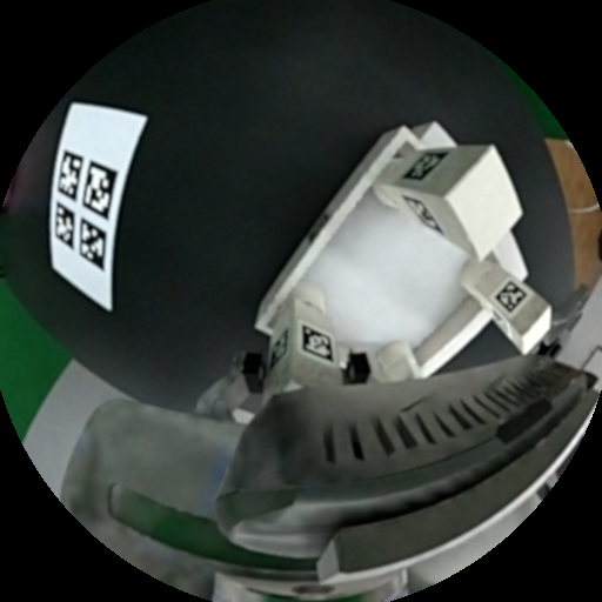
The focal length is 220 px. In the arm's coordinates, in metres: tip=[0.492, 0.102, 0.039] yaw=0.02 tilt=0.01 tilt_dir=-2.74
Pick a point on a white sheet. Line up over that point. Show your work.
White sheet: at (82, 208)
Spot straight below the gripper: (305, 322)
Offset right in the image ≈ -0.220 m
Offset up in the image ≈ 0.103 m
Image right, in the arm's axes = (cos(yaw), sin(yaw)) = (cos(0.02), sin(0.02)) = (1.000, 0.020)
Image up, in the arm's axes = (-sin(yaw), cos(yaw)) = (-0.020, 1.000)
Move = offset right × image right + offset up × image up = -0.220 × (1.000, 0.020) + 0.103 × (-0.020, 1.000) = (-0.222, 0.099) m
Target = tip + move = (0.492, 0.102) + (-0.222, 0.099) = (0.270, 0.201) m
Length of the move = √((-0.222)² + 0.099²) = 0.243 m
Already lined up (within 0.02 m)? 0.243 ≥ 0.02, so no
